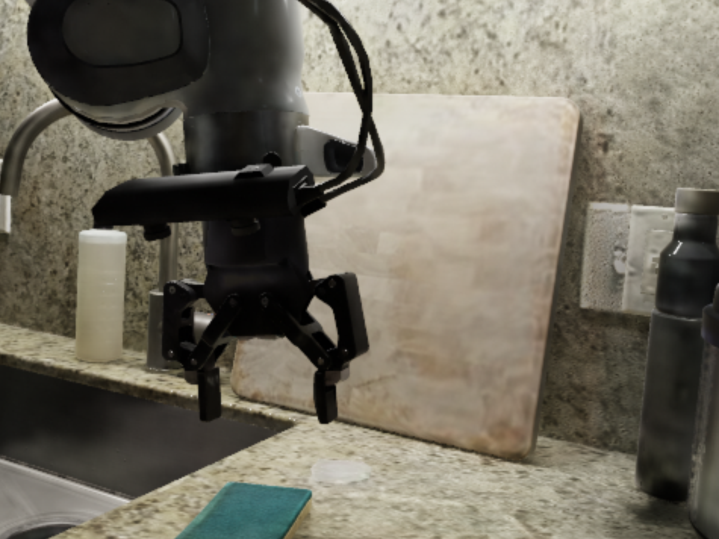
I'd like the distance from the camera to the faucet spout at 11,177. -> approximately 993 mm
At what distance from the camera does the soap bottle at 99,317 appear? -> approximately 1110 mm
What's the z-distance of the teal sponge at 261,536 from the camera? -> approximately 594 mm
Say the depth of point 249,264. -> approximately 546 mm
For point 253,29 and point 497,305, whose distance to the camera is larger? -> point 497,305
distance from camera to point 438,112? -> approximately 912 mm
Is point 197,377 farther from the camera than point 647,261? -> no
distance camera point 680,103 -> approximately 816 mm
